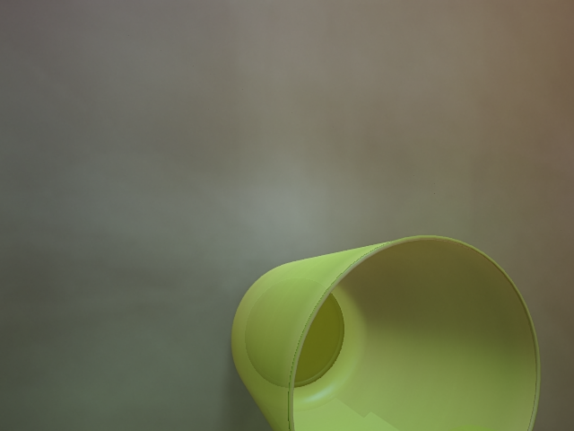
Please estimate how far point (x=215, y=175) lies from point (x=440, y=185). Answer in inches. 4.1 inches
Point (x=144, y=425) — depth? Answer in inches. 7.7 inches
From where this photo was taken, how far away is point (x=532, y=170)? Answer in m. 0.270 meters
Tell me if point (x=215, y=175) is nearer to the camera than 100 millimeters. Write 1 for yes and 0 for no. 0
